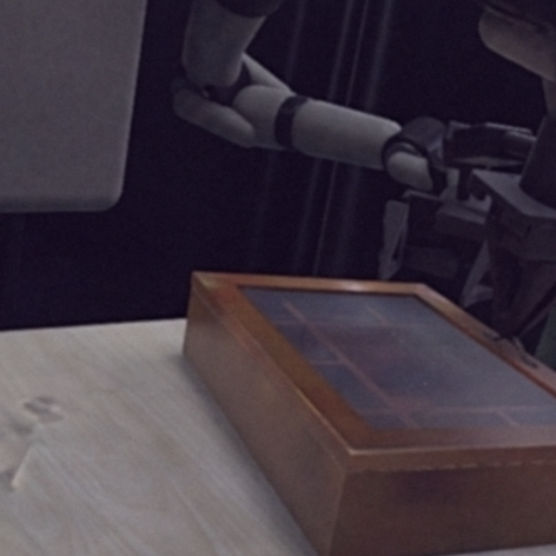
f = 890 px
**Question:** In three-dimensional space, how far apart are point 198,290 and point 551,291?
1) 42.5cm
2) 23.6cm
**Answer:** 2) 23.6cm

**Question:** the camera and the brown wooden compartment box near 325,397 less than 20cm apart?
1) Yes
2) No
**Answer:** 2) No

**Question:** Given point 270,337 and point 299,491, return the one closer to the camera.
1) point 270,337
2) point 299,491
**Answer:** 2) point 299,491

